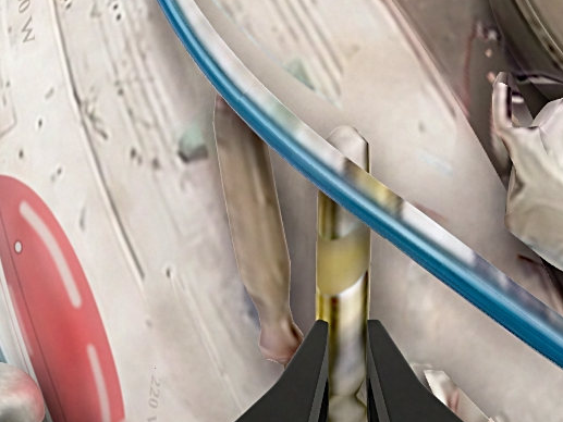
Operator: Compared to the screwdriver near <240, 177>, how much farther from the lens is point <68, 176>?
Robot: 0.025 m
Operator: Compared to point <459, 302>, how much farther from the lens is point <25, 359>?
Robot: 0.023 m
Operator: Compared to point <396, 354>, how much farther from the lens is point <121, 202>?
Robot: 0.054 m
